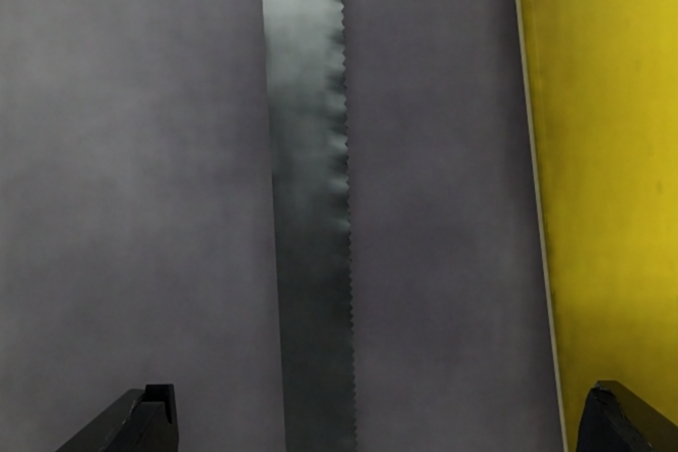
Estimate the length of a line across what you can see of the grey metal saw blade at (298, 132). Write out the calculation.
Real span ~ 1.1 cm
Edge pixels: (270, 134), (345, 131)
Apparent span = sqrt((345 - 270)**2 + (134 - 131)**2) = 75 px
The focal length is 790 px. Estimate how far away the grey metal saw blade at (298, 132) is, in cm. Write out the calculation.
Depth = focal length * real span / apparent span = 790 * 1.1 / 75 = 11.6 cm
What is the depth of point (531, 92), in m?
0.109
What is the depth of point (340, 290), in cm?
12.2
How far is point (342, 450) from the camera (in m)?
0.128
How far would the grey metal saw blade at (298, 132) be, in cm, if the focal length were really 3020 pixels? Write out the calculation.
Depth = focal length * real span / apparent span = 3020 * 1.1 / 75 = 44.3 cm
